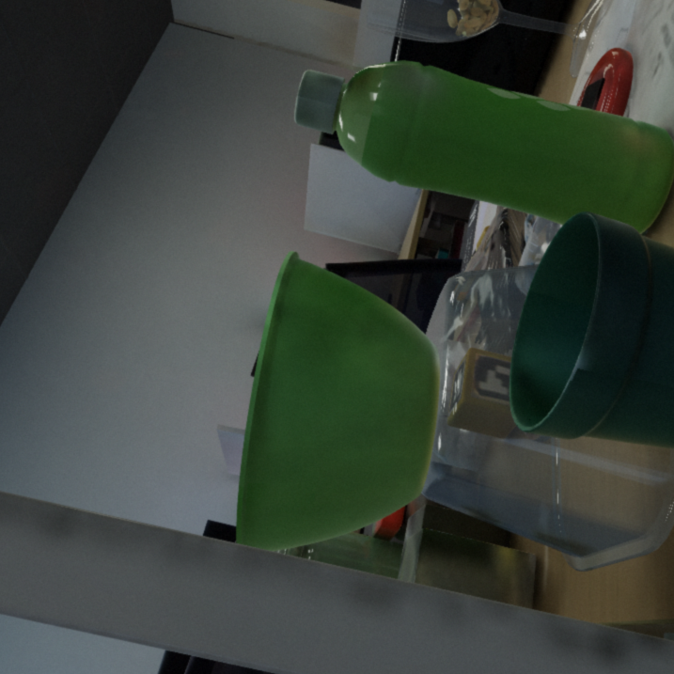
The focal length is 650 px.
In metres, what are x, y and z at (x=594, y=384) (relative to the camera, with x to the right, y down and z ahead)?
(0.071, 0.013, 0.174)

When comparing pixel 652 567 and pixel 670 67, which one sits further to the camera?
pixel 670 67

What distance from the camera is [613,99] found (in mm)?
424

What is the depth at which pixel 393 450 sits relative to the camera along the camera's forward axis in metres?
0.274

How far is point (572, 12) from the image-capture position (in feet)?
2.173

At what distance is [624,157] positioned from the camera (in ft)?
1.063

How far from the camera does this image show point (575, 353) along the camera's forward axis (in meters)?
0.241

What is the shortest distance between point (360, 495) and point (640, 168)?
22.1cm

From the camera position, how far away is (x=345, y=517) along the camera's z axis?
283 millimetres

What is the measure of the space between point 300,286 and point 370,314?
0.034m

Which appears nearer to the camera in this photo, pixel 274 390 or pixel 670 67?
pixel 274 390

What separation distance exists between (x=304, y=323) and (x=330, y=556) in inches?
14.79

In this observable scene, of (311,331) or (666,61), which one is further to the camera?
(666,61)

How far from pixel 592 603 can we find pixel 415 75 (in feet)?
0.934

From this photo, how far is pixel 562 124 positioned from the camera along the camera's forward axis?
328mm

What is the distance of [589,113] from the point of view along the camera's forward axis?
335 mm

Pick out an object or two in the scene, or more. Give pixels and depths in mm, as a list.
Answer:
- green bottle [485,141]: 329 mm
- green bowl [353,463]: 267 mm

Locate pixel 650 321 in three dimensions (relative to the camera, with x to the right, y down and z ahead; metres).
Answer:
(0.086, -0.004, 0.171)
